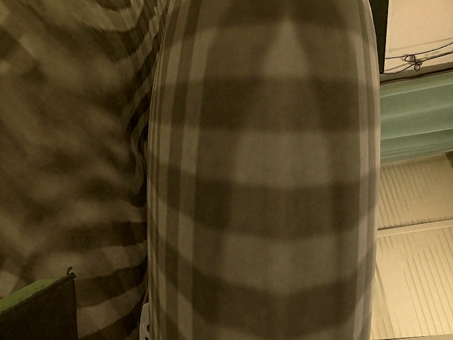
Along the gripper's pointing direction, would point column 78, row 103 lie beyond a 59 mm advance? Yes.
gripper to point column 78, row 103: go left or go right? left
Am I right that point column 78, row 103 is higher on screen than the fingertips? Yes.
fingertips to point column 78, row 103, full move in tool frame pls Left by 91 mm; up by 61 mm; forward by 109 mm.
